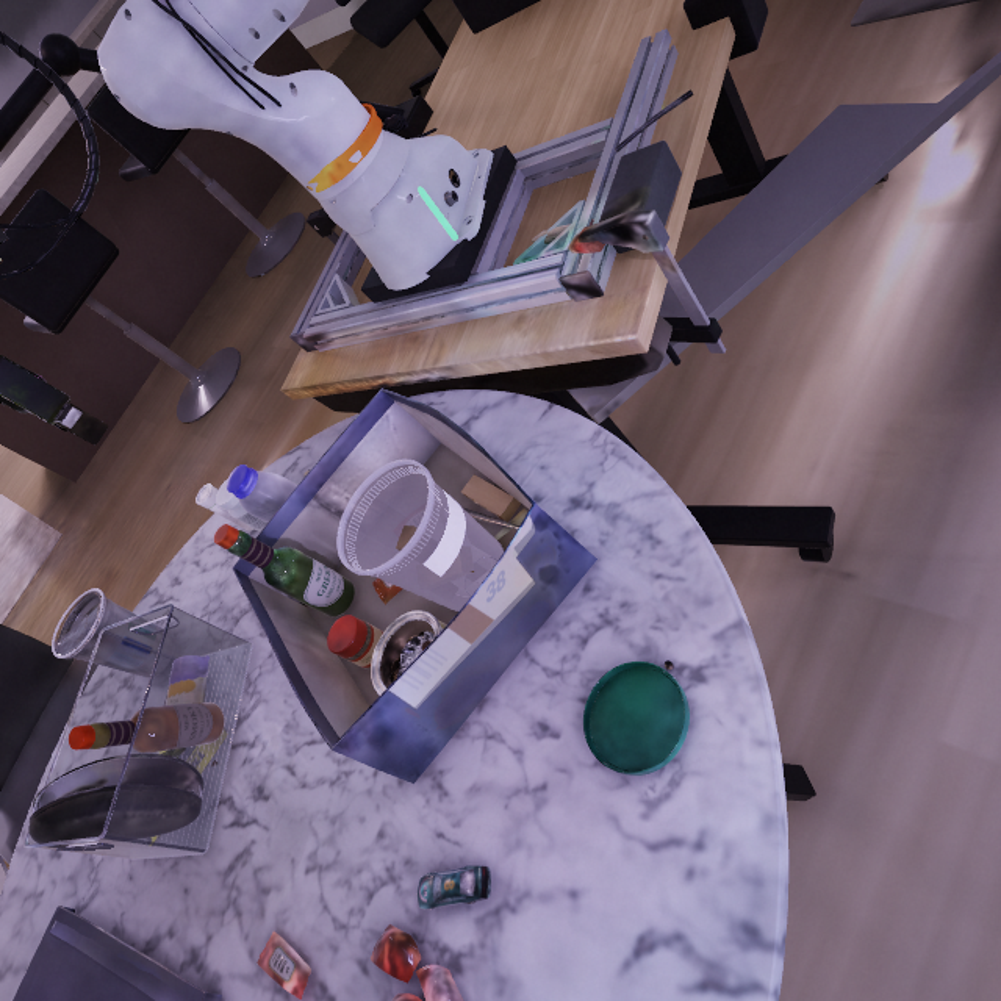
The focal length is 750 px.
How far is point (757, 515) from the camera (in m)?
1.36
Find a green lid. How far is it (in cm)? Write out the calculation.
Position in the image: (642, 729)
Endpoints: (636, 661), (636, 775)
Size in pixels = 775 − 661 = 114 px
Physical size ≈ 9.3 cm
Depth = focal length × physical size ÷ size in pixels = 750 × 9.3 ÷ 114 = 61.2 cm
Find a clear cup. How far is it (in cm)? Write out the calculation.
Position in the image: (373, 540)
Endpoints: (384, 580), (450, 497)
Size in pixels = √((450 − 384)² + (580 − 497)²) = 106 px
Physical size ≈ 9.6 cm
Depth = focal length × physical size ÷ size in pixels = 750 × 9.6 ÷ 106 = 67.9 cm
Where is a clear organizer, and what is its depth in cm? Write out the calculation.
Position in the image: (183, 696)
Endpoints: (68, 719), (229, 754)
Size in pixels = √((229 − 68)² + (754 − 719)²) = 165 px
Physical size ≈ 19.8 cm
Depth = focal length × physical size ÷ size in pixels = 750 × 19.8 ÷ 165 = 90.0 cm
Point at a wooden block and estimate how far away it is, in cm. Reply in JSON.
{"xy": [499, 499], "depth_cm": 80.4}
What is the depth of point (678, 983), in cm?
50.7
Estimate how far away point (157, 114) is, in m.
0.75
